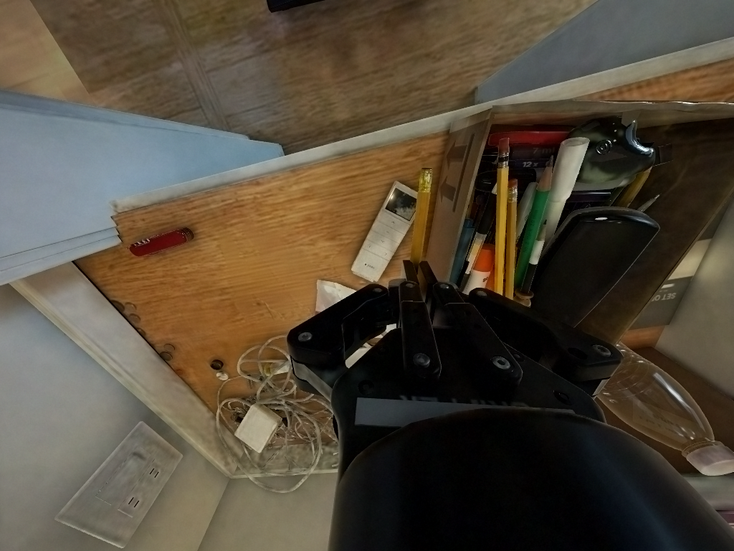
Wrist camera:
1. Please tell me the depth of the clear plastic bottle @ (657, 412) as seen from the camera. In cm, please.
21.2 centimeters
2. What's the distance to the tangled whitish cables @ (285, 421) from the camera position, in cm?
48.8 centimeters
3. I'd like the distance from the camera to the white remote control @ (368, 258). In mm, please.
302 millimeters
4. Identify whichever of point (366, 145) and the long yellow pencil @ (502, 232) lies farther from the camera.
Point (366, 145)
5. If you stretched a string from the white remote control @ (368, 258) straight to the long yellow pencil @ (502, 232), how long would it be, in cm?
15.8 centimeters
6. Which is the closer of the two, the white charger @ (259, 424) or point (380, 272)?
Point (380, 272)
